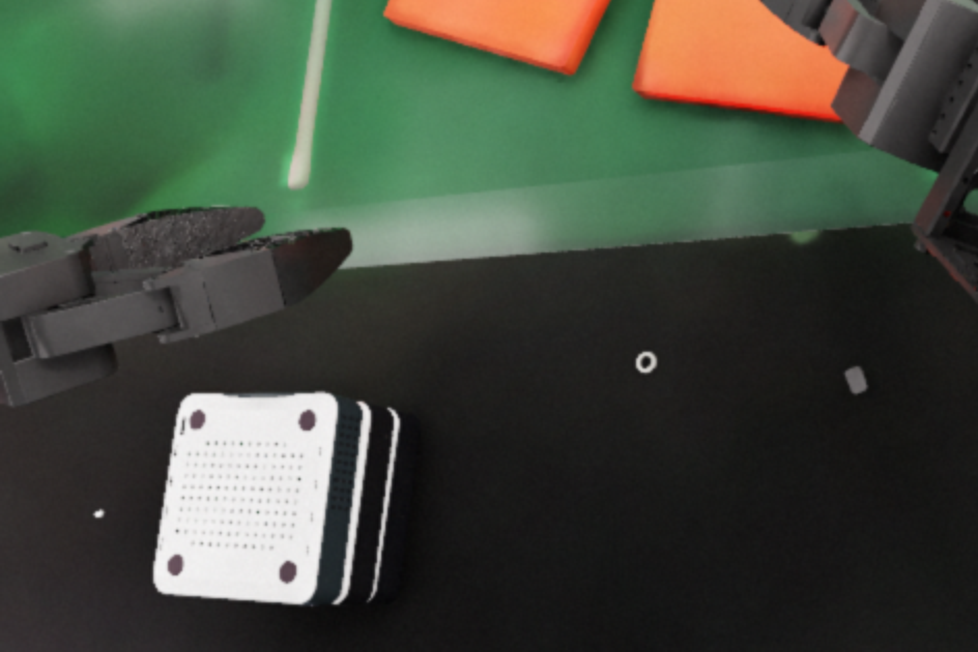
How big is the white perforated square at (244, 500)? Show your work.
Actual size ≈ 9.9 cm
Endpoints: (232, 598), (257, 397)
Size in pixels = √((257 - 232)² + (598 - 397)²) = 203 px
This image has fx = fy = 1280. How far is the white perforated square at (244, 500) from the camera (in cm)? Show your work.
Depth = focal length × actual size / size in pixels = 1280 × 9.9 / 203 = 62.4 cm
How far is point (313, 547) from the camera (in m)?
0.613
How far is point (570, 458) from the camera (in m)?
0.655
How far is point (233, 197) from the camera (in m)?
0.797
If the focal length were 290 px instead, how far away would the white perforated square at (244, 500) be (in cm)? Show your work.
Depth = focal length × actual size / size in pixels = 290 × 9.9 / 203 = 14.1 cm
